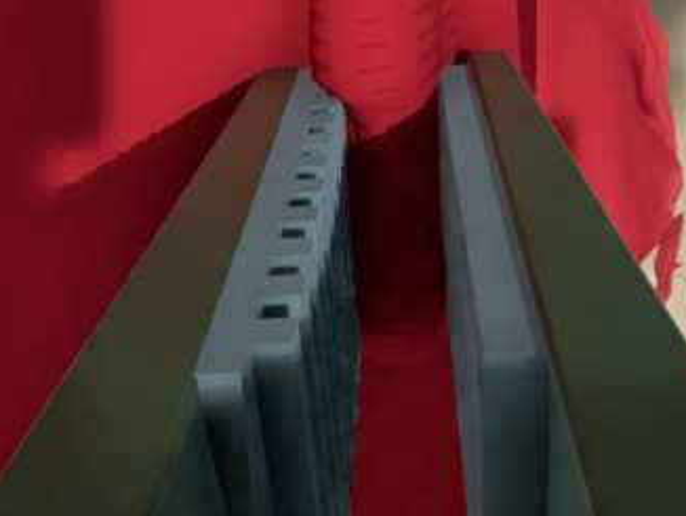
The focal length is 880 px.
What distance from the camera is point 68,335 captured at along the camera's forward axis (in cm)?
8.8

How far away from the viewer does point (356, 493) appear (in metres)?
0.113

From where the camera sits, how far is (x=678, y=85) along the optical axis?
464 millimetres

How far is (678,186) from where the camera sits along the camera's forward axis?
14.2cm

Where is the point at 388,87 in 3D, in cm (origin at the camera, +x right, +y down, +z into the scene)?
(0.4, -1.3, 6.7)

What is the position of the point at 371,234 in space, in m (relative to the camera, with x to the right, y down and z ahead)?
(0.002, -0.002, 0.074)

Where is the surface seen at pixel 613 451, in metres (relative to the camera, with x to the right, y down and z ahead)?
(0.010, 0.007, 0.031)

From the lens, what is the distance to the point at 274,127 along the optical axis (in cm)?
6.4

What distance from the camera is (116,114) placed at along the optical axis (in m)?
0.074

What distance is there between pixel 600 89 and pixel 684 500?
0.102m

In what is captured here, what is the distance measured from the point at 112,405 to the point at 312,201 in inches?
0.82

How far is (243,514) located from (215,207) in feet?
0.064

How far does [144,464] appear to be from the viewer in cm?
3.3

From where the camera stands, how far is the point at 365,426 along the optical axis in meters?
0.106

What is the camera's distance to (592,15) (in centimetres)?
11.9
